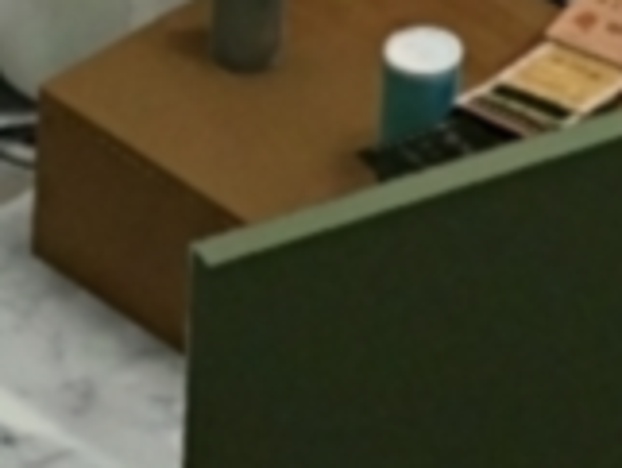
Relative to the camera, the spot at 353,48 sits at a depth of 4.22m.
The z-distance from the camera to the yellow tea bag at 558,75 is 4.10m.
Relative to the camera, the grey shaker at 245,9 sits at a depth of 4.17m.
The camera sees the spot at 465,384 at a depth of 3.68m.
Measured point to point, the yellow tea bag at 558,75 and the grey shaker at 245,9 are 0.20m apart.
